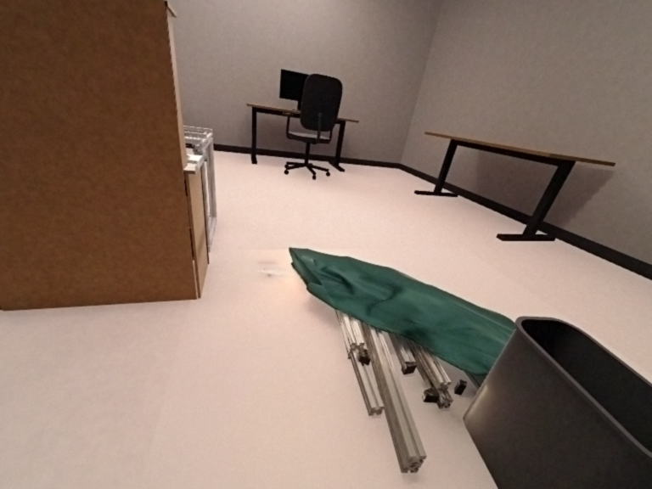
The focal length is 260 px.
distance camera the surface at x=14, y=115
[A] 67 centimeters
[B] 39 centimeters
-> A
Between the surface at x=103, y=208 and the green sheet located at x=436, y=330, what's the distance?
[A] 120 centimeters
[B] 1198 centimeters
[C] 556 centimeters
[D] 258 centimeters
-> A
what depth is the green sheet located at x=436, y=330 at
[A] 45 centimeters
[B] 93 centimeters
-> B
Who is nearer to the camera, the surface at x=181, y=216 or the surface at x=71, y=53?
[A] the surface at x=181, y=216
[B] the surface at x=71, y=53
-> B
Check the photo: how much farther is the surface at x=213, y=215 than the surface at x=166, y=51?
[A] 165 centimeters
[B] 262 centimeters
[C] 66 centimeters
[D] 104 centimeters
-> D
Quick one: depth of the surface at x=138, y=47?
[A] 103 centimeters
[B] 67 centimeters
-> B
